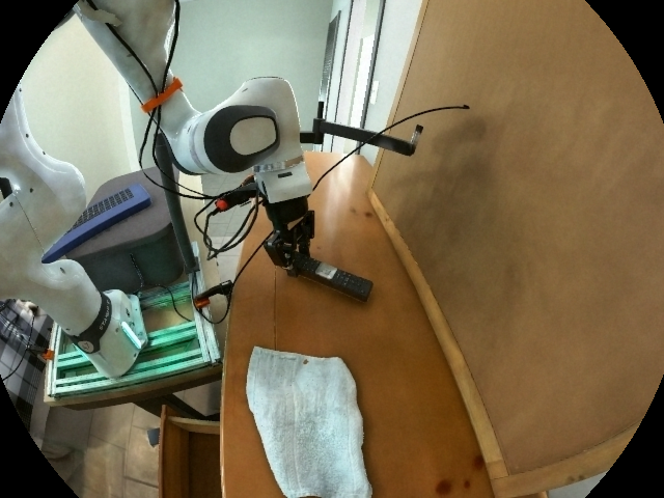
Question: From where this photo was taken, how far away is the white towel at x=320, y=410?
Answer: 28.9 cm

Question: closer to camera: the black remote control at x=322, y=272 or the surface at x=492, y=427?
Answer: The surface at x=492, y=427

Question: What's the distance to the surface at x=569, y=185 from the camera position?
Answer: 18.5 cm

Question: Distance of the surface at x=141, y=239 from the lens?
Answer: 44.0 cm

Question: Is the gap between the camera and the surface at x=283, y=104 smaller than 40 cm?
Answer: Yes

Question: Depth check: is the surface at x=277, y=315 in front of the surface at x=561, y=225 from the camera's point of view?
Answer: No

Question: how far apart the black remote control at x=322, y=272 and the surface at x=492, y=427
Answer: 41.1 cm

